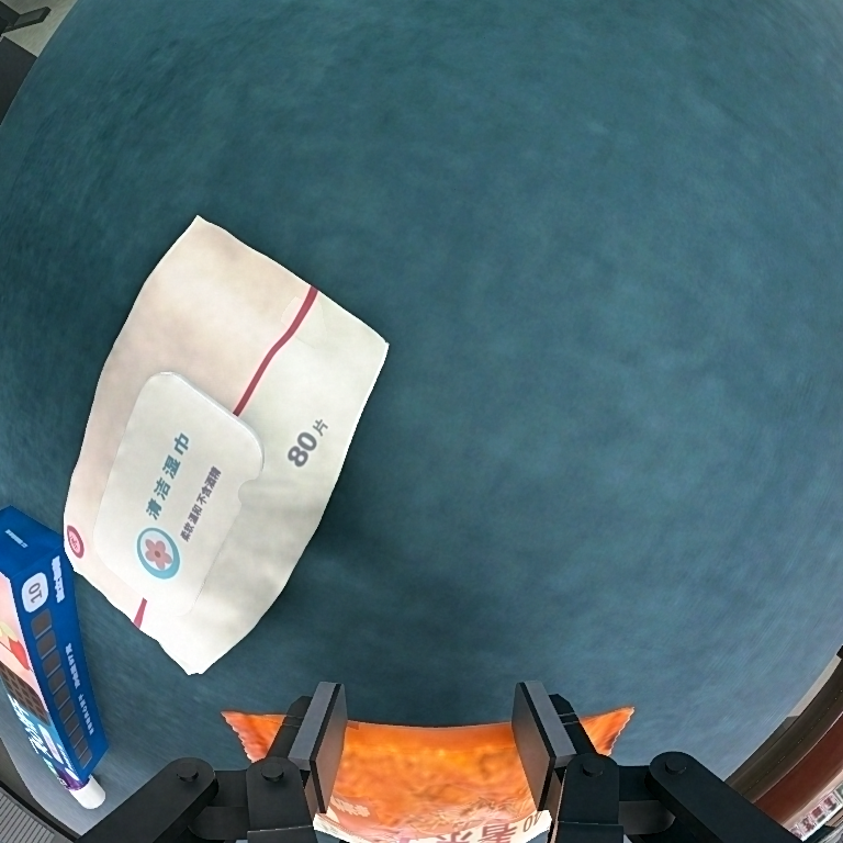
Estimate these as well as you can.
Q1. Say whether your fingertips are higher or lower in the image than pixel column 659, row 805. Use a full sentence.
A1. In the image, the fingertips appear higher than pixel column 659, row 805.

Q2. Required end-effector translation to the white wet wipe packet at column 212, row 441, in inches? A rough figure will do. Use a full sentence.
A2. The end effector reaches the white wet wipe packet at column 212, row 441 with its fingertips after moving 3 inches to the left, 3 inches up and 1 inch forward.

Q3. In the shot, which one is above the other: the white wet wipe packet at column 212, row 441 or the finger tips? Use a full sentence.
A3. The white wet wipe packet at column 212, row 441 appears above the finger tips in the shot.

